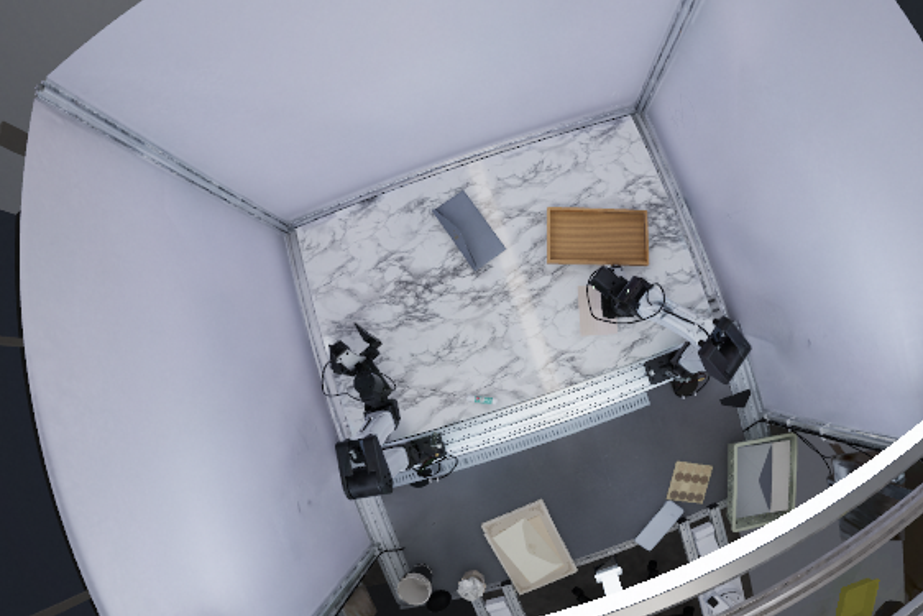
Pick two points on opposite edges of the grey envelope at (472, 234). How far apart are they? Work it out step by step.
Actual size ≈ 21.9 cm
Opposite edges: (448, 200), (491, 260)
Apparent size = √((491 − 448)² + (260 − 200)²) = 74 px
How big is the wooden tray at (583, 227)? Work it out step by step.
Actual size ≈ 27.2 cm
Opposite edges: (550, 236), (643, 236)
Apparent size = 643 − 550 = 93 px
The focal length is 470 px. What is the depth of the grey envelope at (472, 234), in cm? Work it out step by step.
Distance from the camera = focal length × actual size ÷ apparent size = 470 × 21.9 ÷ 74 = 139.1 cm
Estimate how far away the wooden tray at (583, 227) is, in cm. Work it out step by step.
Distance from the camera = focal length × actual size ÷ apparent size = 470 × 27.2 ÷ 93 = 137.5 cm
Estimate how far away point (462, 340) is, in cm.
129.1
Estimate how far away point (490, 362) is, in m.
1.28
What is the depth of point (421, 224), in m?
1.34
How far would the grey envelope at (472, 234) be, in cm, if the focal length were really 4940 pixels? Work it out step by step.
Distance from the camera = focal length × actual size ÷ apparent size = 4940 × 21.9 ÷ 74 = 1462.0 cm
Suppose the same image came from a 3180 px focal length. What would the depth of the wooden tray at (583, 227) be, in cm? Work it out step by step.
Distance from the camera = focal length × actual size ÷ apparent size = 3180 × 27.2 ÷ 93 = 930.1 cm
